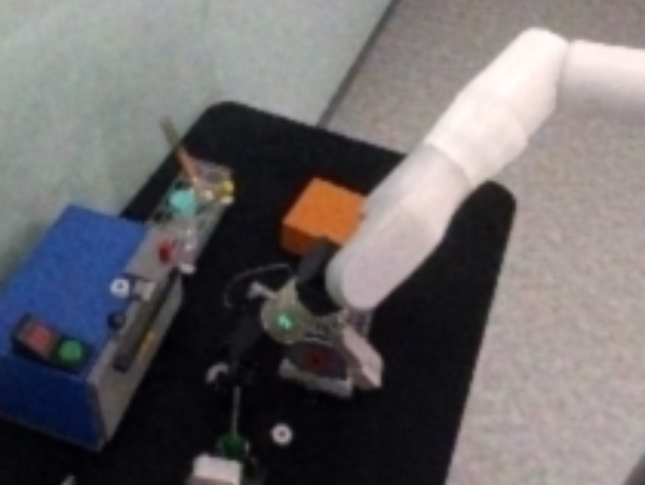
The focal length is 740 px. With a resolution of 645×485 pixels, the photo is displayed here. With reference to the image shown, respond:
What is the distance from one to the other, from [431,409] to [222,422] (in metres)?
0.275

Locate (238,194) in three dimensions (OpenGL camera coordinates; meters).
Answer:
(-0.147, 0.086, -1.253)

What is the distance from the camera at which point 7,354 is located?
837 millimetres

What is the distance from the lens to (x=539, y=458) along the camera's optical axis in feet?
5.970

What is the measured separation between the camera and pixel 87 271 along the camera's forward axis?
91.9 centimetres

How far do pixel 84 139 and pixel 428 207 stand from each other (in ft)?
1.755

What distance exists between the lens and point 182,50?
123.7 cm

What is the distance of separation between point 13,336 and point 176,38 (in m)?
0.596

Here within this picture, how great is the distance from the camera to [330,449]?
983mm

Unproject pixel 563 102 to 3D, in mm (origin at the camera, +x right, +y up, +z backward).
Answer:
(261, 156, -809)

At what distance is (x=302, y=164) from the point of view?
1315mm

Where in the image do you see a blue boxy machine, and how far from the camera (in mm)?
(78, 379), 826 mm

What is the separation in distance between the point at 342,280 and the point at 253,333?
0.690ft

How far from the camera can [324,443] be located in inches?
38.88

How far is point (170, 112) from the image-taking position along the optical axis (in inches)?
50.39
